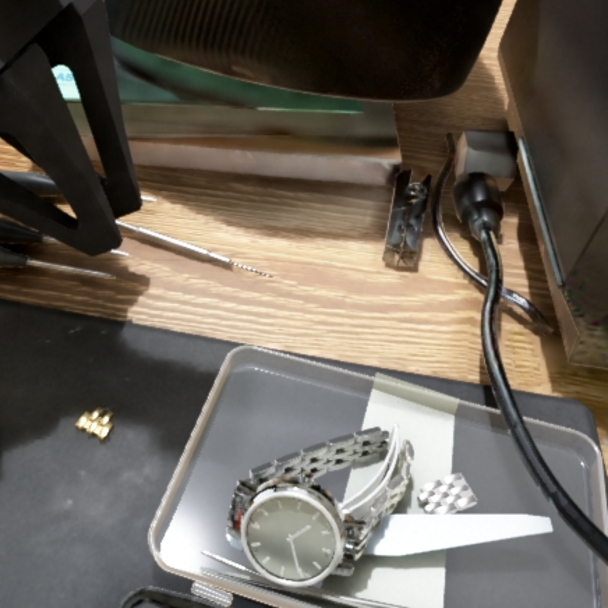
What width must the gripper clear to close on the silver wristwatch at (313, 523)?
0.050 metres

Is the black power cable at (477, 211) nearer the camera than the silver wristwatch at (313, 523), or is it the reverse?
the silver wristwatch

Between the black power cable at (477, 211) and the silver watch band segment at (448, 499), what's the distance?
0.135 metres

